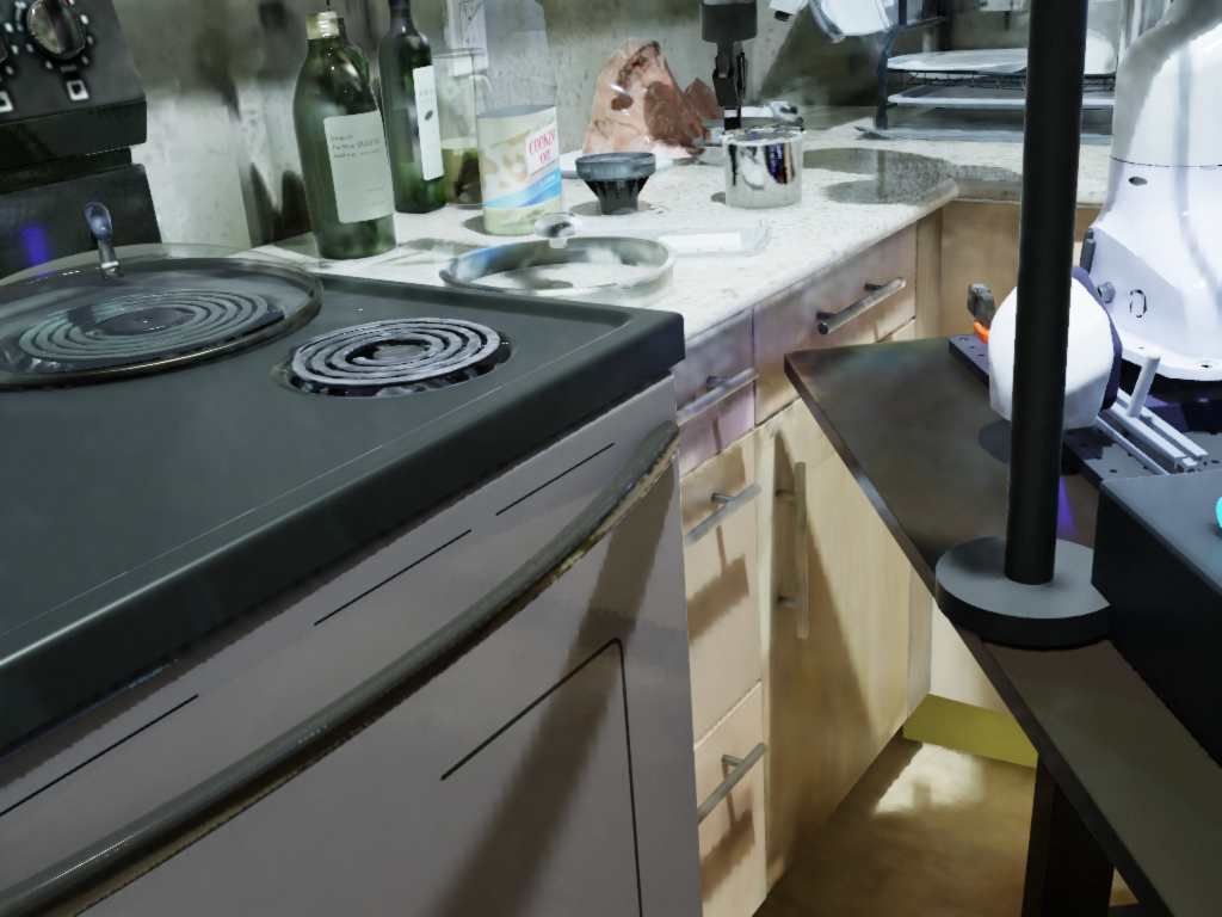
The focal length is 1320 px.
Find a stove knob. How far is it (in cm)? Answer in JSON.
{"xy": [50, 31], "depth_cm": 112.1}
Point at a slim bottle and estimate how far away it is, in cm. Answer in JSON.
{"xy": [417, 149], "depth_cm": 160.9}
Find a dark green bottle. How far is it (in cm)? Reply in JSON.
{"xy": [350, 118], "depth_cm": 137.6}
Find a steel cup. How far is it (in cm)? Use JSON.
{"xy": [779, 152], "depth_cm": 150.6}
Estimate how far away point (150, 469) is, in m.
0.755
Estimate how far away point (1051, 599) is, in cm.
77.1
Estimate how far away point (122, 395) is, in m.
0.888
